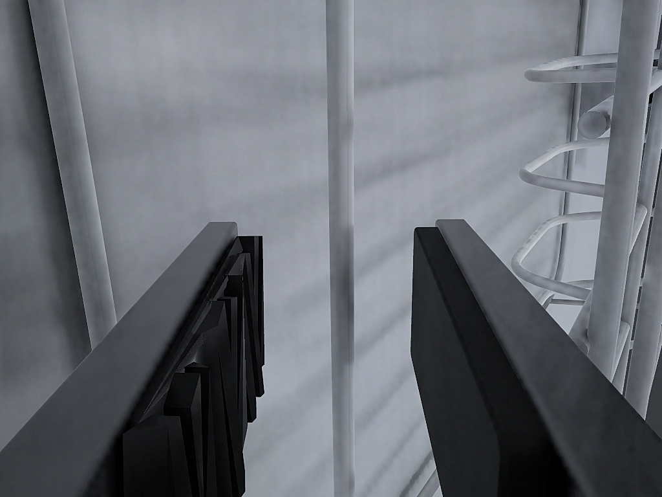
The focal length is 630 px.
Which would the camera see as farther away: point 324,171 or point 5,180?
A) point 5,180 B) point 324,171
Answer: B
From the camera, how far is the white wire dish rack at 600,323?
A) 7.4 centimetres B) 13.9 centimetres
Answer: A
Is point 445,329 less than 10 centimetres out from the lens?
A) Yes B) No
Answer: A
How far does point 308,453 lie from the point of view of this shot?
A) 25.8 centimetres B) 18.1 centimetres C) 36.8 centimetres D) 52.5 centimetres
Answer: B
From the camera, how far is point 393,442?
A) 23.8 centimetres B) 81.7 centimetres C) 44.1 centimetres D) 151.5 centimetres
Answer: A
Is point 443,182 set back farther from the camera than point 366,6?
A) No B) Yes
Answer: B
